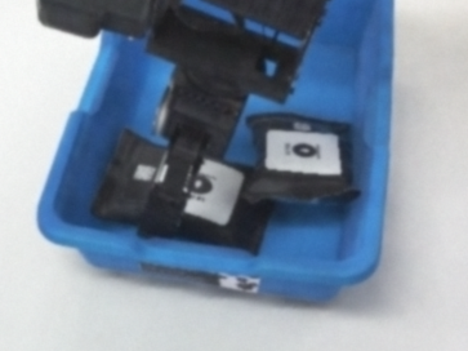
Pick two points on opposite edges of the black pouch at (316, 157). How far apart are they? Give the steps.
True span ~ 7.4 cm
Endpoints: (256, 157), (353, 158)
Span in pixels = sqrt((353 - 256)**2 + (158 - 157)**2) = 97 px
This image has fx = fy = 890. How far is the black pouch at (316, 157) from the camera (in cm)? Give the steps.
Distance from the camera = focal length * true span / span in pixels = 890 * 7.4 / 97 = 67.9 cm
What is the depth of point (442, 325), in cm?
62.7
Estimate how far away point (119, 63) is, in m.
0.76
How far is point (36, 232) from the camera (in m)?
0.71
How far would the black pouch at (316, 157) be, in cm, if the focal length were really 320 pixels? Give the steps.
Distance from the camera = focal length * true span / span in pixels = 320 * 7.4 / 97 = 24.4 cm
